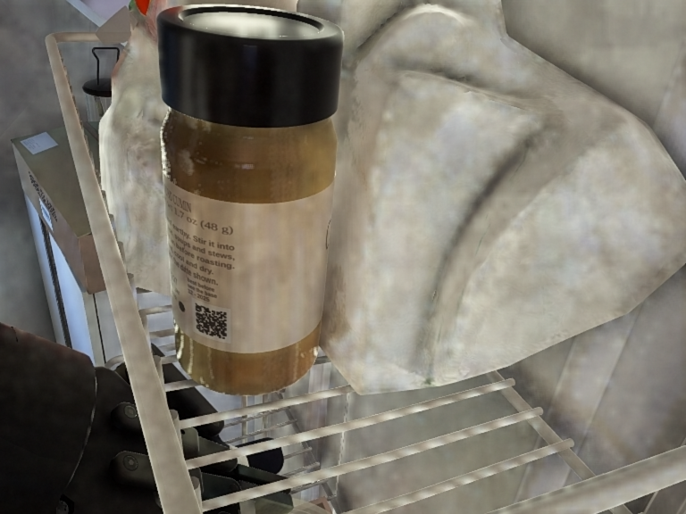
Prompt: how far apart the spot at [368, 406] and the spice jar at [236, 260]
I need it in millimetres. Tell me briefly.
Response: Just about 197 millimeters.

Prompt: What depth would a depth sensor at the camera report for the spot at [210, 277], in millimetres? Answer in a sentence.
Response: It's 152 millimeters away.

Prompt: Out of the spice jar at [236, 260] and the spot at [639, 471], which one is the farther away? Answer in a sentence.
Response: The spice jar at [236, 260] sits farther back.

